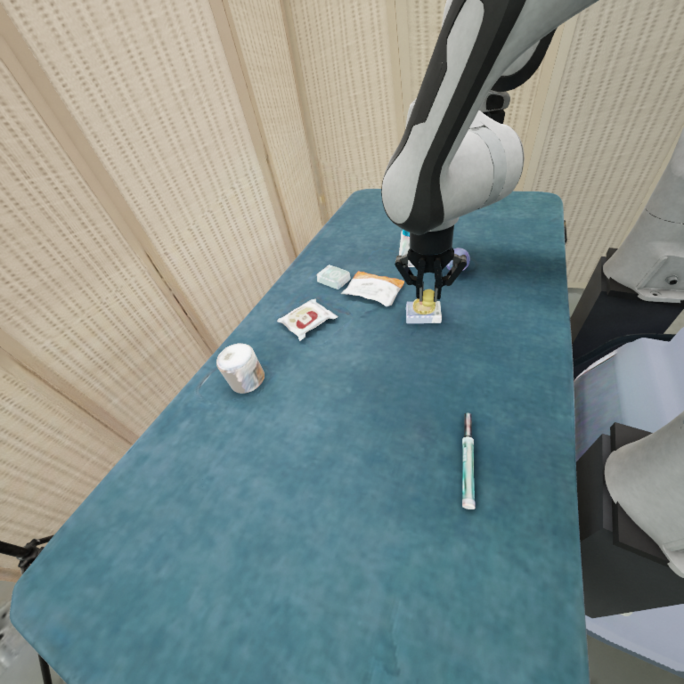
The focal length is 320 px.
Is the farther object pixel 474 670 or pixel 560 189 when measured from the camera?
pixel 560 189

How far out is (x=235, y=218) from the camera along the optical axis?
124.7cm

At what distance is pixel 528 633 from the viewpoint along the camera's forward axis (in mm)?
345

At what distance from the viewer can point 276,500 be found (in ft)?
1.575

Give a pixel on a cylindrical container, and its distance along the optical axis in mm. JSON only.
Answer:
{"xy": [254, 376], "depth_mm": 612}

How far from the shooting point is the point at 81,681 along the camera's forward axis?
37.0 centimetres

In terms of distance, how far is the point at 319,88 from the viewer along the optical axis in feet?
4.452

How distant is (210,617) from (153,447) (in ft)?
0.963

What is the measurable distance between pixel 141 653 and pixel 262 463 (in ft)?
0.815

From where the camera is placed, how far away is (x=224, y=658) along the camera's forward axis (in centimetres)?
36.6

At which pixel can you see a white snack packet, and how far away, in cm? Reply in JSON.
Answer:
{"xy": [312, 316], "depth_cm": 71.9}

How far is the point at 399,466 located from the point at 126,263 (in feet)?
3.665

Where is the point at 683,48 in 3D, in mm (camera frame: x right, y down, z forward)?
(1095, -940, 1022)

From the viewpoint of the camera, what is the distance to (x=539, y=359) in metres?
0.585

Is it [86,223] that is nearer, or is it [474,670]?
[474,670]

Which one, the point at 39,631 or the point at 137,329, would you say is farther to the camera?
the point at 137,329

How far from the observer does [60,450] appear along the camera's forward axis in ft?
3.330

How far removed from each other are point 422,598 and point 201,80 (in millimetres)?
1352

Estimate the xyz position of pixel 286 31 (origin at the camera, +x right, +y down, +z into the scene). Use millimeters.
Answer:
(-218, -1214, 1247)
